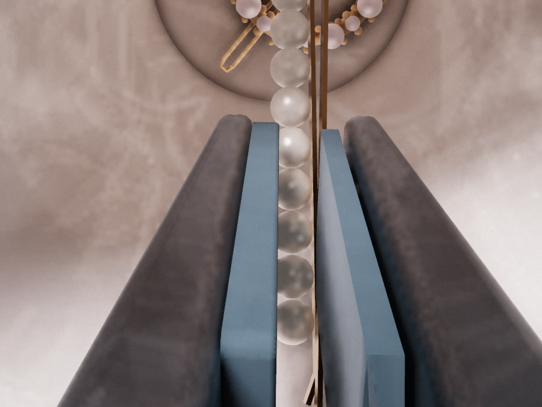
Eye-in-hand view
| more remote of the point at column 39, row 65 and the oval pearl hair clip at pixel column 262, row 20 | the oval pearl hair clip at pixel column 262, row 20 |
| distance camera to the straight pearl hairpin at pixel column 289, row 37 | 8.3 cm |
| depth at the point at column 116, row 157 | 10.8 cm |
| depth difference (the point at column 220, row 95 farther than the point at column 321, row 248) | 9.4 cm |
